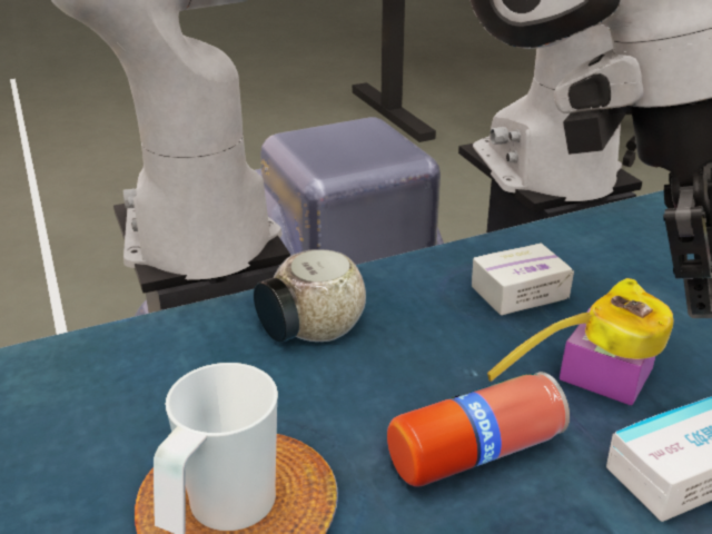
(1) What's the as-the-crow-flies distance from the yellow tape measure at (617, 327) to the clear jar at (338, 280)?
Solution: roughly 260 mm
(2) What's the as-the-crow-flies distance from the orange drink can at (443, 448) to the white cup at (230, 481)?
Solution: roughly 164 mm
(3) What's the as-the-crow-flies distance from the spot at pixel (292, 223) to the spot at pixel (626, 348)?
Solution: roughly 557 mm
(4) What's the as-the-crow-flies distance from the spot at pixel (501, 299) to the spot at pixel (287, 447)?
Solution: roughly 289 mm
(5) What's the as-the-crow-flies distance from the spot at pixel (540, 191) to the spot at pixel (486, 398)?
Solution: roughly 490 mm
